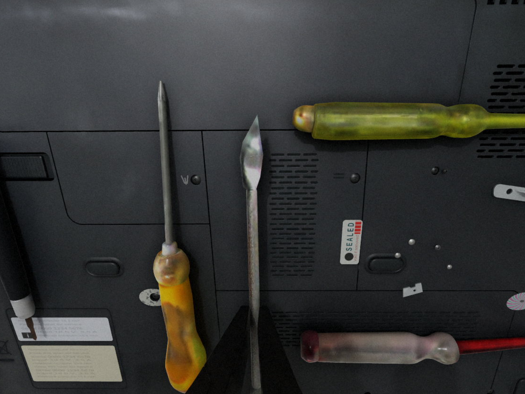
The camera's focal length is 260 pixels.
(1) Are my fingertips within 6.2 cm of the yellow screwdriver at pixel <176, 270>? Return JSON.
Solution: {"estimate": true}
